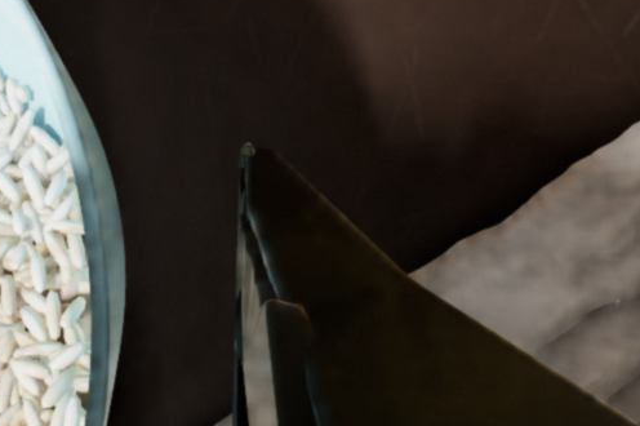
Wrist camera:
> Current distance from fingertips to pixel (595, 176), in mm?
56
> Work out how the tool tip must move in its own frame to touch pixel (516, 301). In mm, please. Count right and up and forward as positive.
(46, -18, 10)
